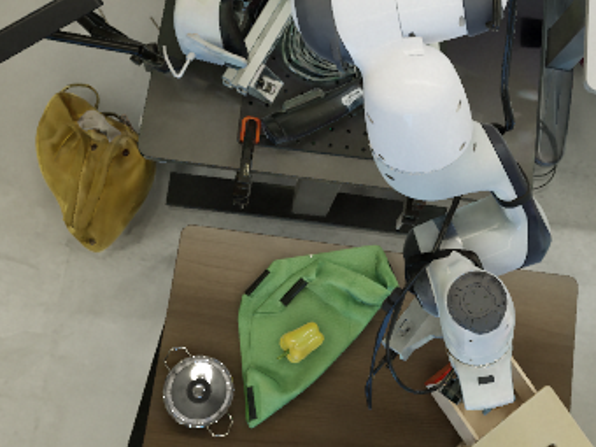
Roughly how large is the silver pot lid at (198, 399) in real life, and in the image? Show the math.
Actual size ≈ 9.6 cm
Endpoints: (198, 356), (198, 425)
Size in pixels = 425 - 356 = 69 px
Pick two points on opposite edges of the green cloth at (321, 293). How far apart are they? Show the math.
Actual size ≈ 27.0 cm
Endpoints: (242, 373), (370, 245)
Size in pixels = √((370 - 242)² + (373 - 245)²) = 181 px
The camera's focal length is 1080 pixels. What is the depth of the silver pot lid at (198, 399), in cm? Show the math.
Distance from the camera = focal length · actual size / size in pixels = 1080 · 9.6 / 69 = 150.3 cm
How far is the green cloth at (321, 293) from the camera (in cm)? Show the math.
Distance from the camera = focal length · actual size / size in pixels = 1080 · 27.0 / 181 = 161.1 cm
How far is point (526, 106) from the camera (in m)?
1.715
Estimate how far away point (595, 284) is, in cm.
244.3
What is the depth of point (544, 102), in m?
2.506
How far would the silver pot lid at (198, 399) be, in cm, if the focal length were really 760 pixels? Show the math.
Distance from the camera = focal length · actual size / size in pixels = 760 · 9.6 / 69 = 105.7 cm
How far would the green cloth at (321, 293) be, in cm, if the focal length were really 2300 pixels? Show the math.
Distance from the camera = focal length · actual size / size in pixels = 2300 · 27.0 / 181 = 343.1 cm
